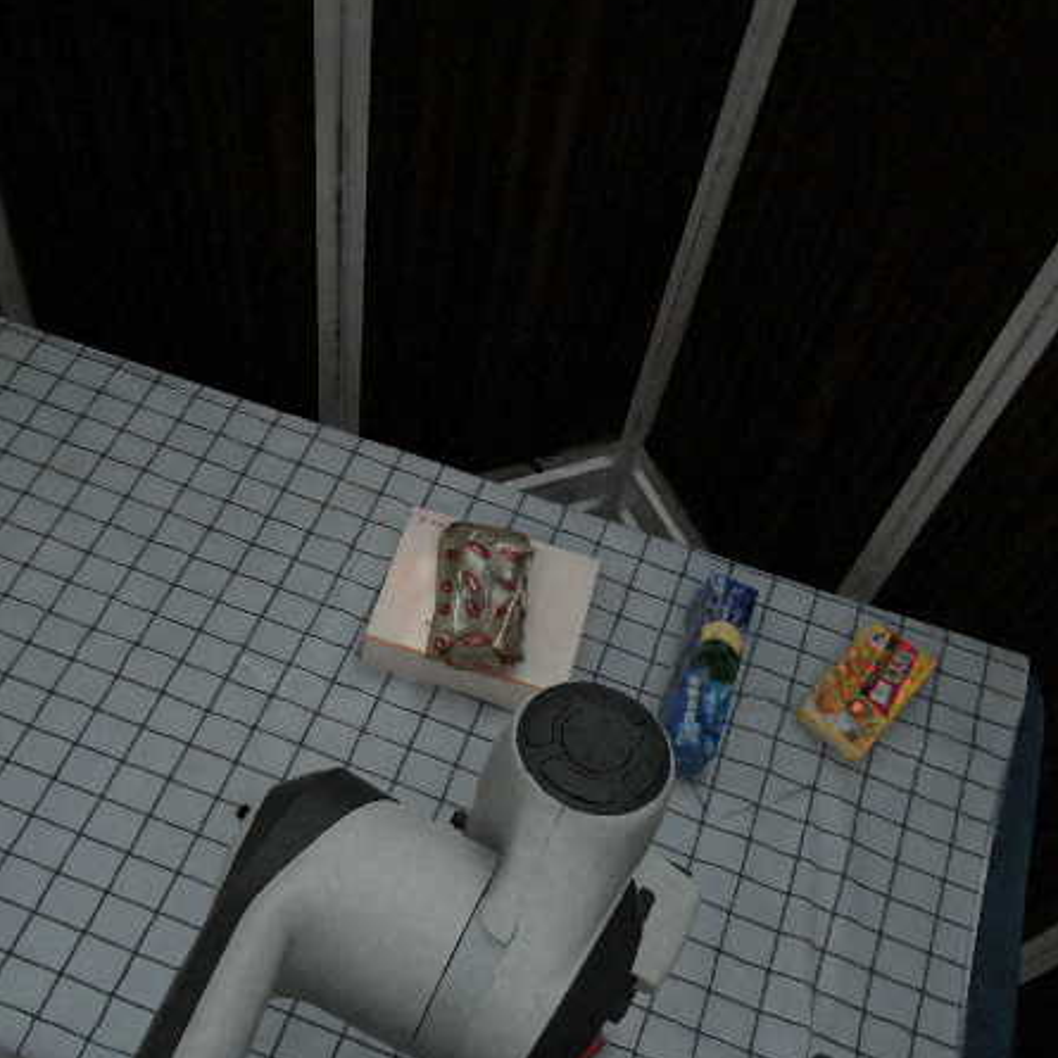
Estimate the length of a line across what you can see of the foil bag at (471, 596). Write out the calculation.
Physical span ≈ 8.9 cm
Edge pixels: (435, 592), (524, 603)
Span in the image = √((524 - 435)² + (603 - 592)²) = 90 px
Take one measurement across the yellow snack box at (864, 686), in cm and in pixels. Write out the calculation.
Physical span ≈ 8.0 cm
Edge pixels: (834, 661), (896, 712)
Span in the image = √((896 - 834)² + (712 - 661)²) = 80 px
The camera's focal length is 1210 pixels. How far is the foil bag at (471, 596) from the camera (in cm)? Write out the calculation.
Depth = focal length · physical span / span in the image = 1210 · 8.9 / 90 = 119.7 cm
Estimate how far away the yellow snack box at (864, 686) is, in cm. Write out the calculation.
Depth = focal length · physical span / span in the image = 1210 · 8.0 / 80 = 121.0 cm
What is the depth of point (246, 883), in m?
0.494
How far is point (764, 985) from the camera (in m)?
1.086
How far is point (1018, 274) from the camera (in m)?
1.175
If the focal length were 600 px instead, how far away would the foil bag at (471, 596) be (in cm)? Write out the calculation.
Depth = focal length · physical span / span in the image = 600 · 8.9 / 90 = 59.3 cm
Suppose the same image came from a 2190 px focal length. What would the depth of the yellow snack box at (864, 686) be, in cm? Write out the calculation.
Depth = focal length · physical span / span in the image = 2190 · 8.0 / 80 = 219.0 cm
